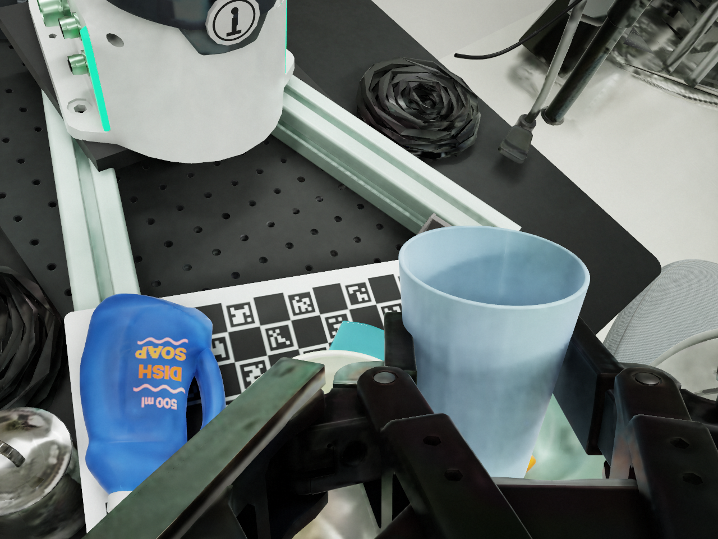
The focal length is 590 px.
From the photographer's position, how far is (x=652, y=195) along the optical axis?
1.80 m

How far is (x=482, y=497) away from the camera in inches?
3.26

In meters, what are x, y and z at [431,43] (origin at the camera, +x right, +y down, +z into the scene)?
(0.240, -0.752, 1.954)

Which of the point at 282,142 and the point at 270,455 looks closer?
the point at 270,455

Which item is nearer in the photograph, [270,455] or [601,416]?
[270,455]

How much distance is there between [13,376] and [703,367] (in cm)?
57.7

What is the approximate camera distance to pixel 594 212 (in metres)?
0.58

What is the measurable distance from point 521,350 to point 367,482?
0.05 m

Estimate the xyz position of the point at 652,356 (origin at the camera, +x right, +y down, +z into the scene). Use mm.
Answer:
(391, 115, 782)

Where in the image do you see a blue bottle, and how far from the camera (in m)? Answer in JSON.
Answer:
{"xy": [125, 330], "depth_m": 0.311}

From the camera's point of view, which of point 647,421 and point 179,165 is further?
point 179,165

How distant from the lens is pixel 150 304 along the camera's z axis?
1.056 feet

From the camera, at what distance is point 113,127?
40.7 centimetres

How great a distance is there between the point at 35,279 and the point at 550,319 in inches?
15.37

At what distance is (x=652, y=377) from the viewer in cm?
12.3

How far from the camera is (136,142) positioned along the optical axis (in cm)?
41.3

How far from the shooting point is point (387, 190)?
483mm

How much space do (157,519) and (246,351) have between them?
11.13 inches
